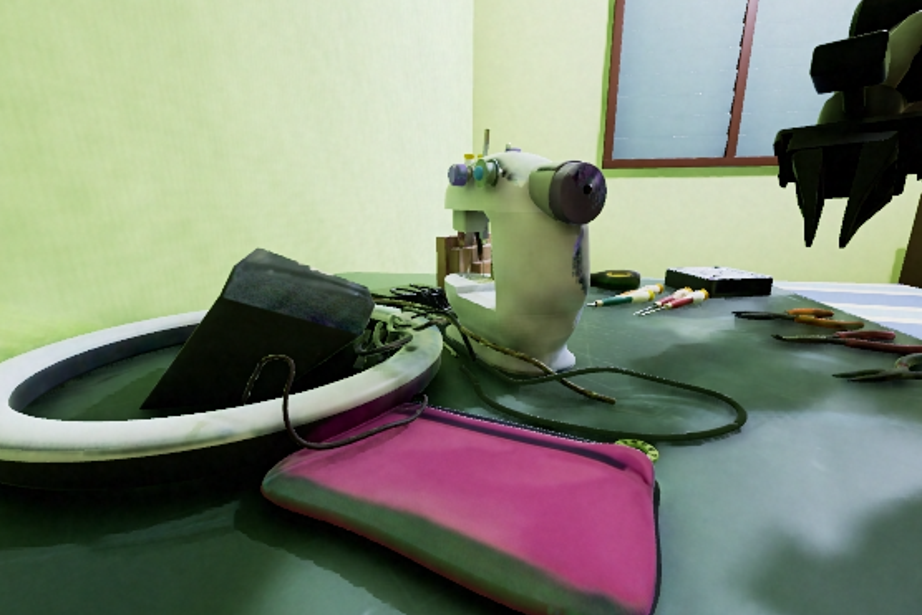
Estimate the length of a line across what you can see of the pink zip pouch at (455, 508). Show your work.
Physical size ≈ 15.7 cm
Endpoints: (265, 476), (659, 544)
Size in the image = √((659 − 265)² + (544 − 476)²) = 400 px
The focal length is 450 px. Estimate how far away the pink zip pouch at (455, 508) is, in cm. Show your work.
Distance = focal length × physical size ÷ size in the image = 450 × 15.7 ÷ 400 = 17.7 cm
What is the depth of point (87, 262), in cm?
36.9
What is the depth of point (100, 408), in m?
0.29
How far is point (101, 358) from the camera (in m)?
0.35
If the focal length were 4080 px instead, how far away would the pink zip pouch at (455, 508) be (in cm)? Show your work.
Distance = focal length × physical size ÷ size in the image = 4080 × 15.7 ÷ 400 = 160.1 cm
